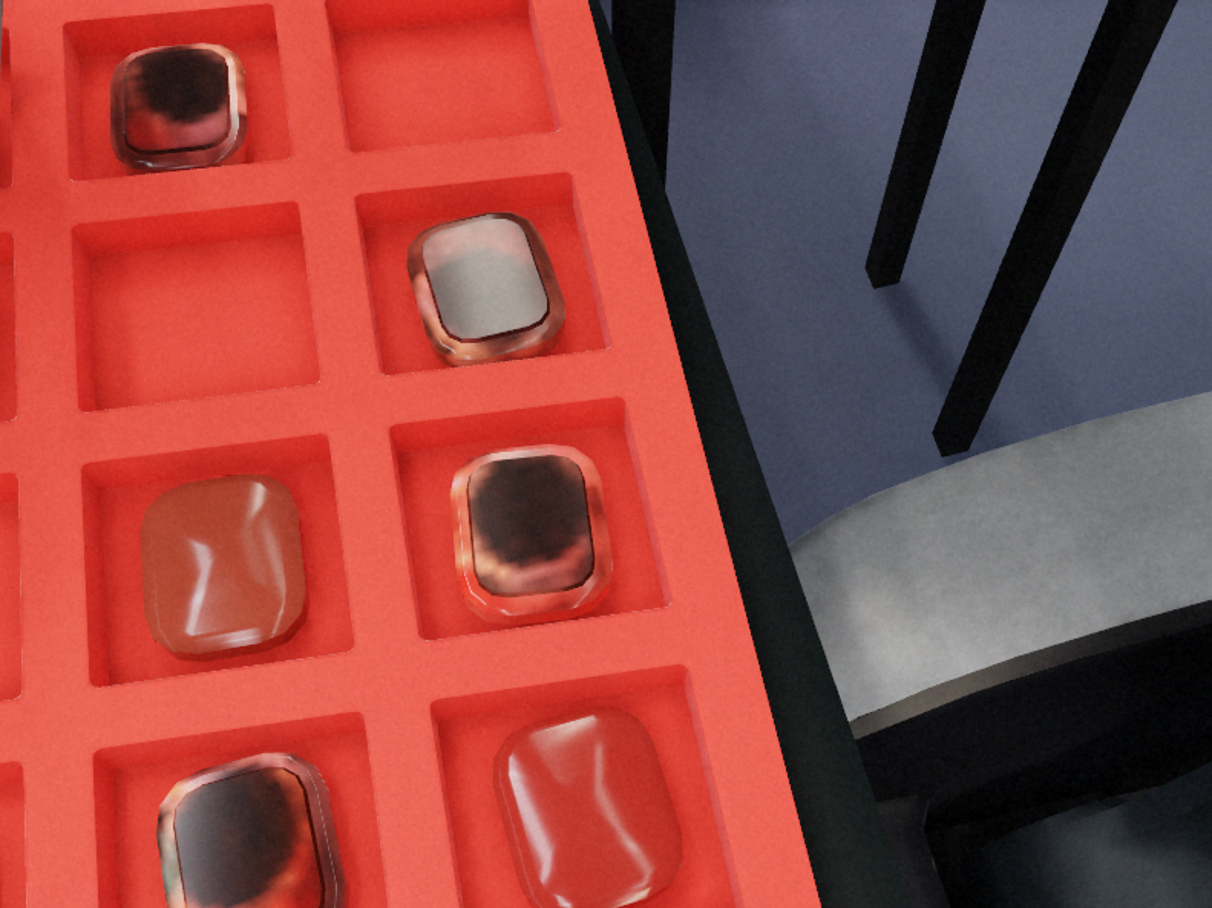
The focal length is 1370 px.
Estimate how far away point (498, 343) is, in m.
0.310
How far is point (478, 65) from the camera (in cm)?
35.6
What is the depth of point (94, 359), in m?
0.314
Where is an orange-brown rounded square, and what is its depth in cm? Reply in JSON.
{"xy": [192, 553], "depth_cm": 28.4}
